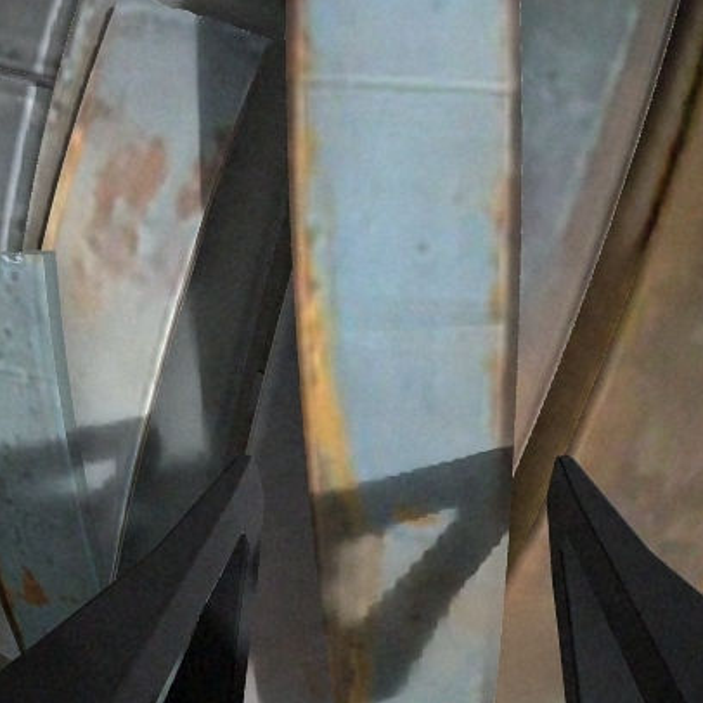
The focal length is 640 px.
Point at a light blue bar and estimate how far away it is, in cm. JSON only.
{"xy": [421, 444], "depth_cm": 12.6}
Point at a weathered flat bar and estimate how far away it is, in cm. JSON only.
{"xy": [4, 390], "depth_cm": 14.7}
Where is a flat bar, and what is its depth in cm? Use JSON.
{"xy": [120, 236], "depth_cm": 14.5}
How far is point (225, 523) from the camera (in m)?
0.098
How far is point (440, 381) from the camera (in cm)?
12.3
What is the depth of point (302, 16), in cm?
10.7
